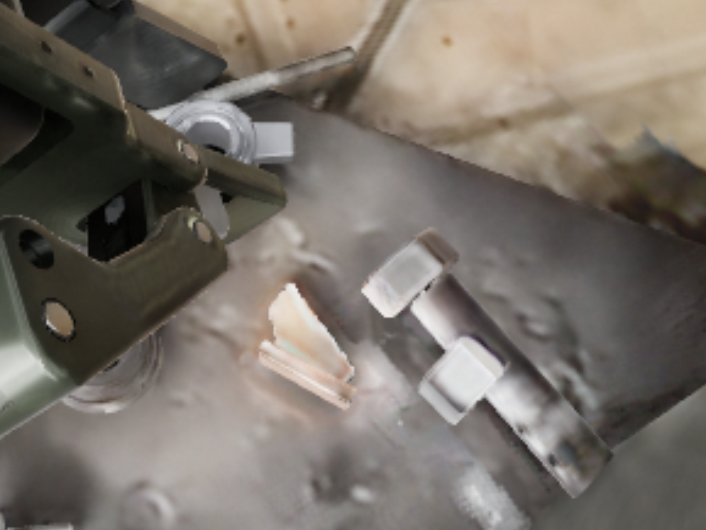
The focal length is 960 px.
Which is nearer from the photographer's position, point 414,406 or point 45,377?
point 45,377

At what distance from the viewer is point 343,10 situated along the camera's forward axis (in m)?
0.261

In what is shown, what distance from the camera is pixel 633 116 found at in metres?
0.259

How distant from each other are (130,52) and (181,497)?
94 millimetres

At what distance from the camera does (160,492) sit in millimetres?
203

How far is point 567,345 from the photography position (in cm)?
22.6

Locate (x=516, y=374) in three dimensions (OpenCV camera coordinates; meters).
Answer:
(0.029, 0.019, 0.181)

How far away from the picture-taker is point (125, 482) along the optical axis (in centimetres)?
20.3

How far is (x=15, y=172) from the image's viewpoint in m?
0.152

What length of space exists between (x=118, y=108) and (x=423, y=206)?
0.102m

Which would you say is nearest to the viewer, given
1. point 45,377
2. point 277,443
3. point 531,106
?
point 45,377

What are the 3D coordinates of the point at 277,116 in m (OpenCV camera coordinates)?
(-0.019, -0.038, 0.240)

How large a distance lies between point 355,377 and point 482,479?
34mm

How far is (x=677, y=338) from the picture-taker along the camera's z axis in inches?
9.03

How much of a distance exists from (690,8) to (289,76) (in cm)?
12.0

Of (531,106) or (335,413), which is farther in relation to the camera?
(531,106)

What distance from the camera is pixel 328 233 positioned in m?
0.229

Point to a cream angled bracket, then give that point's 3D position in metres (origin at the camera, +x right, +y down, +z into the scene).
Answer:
[323, 377], at (-0.006, 0.023, 0.201)
